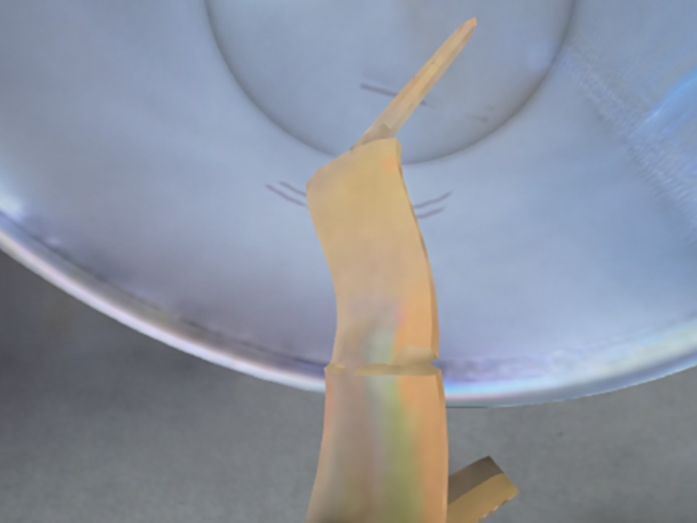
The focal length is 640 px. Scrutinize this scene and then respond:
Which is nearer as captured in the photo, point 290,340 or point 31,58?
point 290,340

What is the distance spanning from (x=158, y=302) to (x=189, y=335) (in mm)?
10

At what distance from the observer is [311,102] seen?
0.465 meters

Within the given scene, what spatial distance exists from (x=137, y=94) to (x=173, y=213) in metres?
0.099

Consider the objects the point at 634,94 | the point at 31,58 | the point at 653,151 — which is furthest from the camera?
the point at 634,94

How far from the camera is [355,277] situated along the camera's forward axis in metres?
0.089

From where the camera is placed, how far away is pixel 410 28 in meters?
0.449

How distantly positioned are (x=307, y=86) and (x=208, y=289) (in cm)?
33.3

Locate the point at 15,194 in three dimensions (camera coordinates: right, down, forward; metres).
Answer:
(-0.074, -0.015, 0.145)

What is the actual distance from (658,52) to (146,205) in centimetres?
24.5

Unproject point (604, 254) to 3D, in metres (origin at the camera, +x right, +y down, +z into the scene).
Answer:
(0.079, -0.002, 0.195)

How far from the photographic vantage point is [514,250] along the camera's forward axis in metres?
0.226

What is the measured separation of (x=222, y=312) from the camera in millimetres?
149

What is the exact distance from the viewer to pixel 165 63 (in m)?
0.332

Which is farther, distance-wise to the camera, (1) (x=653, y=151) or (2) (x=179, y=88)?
(2) (x=179, y=88)

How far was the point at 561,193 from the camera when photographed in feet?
0.882

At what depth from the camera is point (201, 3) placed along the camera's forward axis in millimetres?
444

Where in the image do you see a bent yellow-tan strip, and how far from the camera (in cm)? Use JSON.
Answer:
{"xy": [371, 460], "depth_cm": 7.6}
